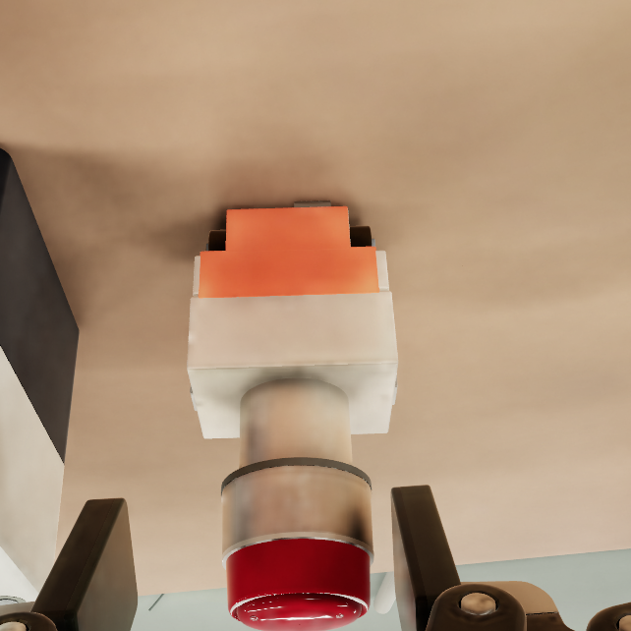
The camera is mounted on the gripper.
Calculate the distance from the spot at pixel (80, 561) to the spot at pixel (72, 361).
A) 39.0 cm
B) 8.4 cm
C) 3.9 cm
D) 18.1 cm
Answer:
B)
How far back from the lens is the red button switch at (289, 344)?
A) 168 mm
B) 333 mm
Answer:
A)
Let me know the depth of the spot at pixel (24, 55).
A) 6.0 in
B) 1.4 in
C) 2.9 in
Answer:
A)
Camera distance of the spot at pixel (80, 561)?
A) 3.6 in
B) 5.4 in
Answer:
B)
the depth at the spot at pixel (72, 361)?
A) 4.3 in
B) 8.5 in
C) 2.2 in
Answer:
B)
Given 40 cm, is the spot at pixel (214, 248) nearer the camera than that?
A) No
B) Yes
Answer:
B)
